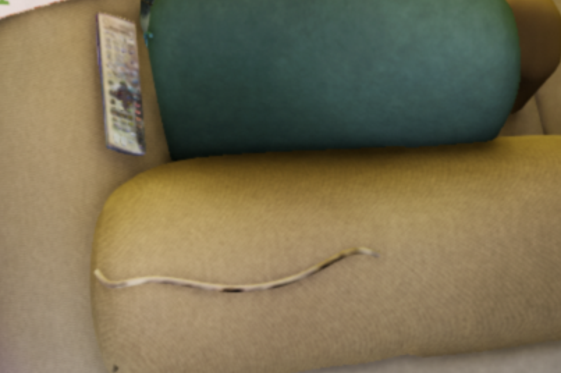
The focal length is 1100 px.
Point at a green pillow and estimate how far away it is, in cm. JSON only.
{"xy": [233, 54], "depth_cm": 120.4}
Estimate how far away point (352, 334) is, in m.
1.116
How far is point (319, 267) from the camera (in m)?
1.100
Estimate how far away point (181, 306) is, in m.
1.059
